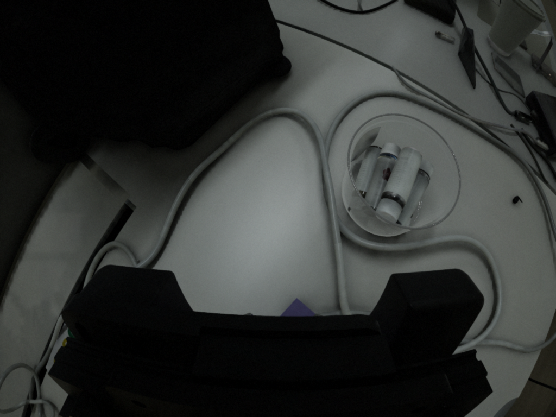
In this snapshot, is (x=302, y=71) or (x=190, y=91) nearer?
(x=190, y=91)

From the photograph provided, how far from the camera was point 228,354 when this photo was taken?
0.03 m

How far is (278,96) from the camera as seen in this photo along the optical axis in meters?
0.33

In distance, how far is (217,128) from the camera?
0.32 meters

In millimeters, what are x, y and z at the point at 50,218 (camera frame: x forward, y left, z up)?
(303, 344, -14)

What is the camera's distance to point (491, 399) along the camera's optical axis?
0.20 m

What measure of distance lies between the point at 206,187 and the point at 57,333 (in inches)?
11.22

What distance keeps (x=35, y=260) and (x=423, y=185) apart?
0.53 metres

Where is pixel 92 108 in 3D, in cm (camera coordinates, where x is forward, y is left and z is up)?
(21.3, 18.9, 10.1)

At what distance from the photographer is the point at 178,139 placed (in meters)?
0.29

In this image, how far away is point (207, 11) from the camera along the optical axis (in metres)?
0.19

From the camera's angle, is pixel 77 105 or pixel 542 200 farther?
pixel 542 200

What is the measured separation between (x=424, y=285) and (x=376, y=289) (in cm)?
23.6

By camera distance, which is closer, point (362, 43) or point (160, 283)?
point (160, 283)

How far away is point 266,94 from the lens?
332 millimetres

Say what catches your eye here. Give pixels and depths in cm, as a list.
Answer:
- drink cup (505, 29): 29.7 cm
- clear cup (402, 128): 24.5 cm
- power strip cord (50, 405): 21.3 cm
- light grey cable (395, 93): 31.7 cm
- flat grey slab (504, 68): 33.6 cm
- small white cylinder (394, 202): 21.5 cm

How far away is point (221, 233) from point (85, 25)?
0.790 ft

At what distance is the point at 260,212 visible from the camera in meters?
0.29
